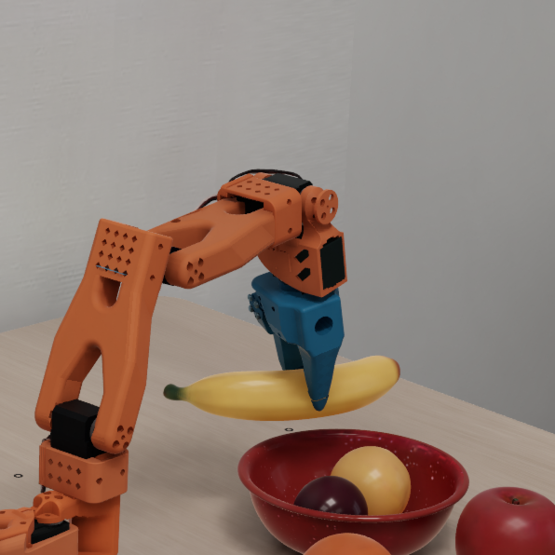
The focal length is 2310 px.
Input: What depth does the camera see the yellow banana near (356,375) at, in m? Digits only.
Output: 1.67
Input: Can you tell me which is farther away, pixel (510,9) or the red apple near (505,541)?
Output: pixel (510,9)
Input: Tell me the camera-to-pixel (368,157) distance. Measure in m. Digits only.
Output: 2.41
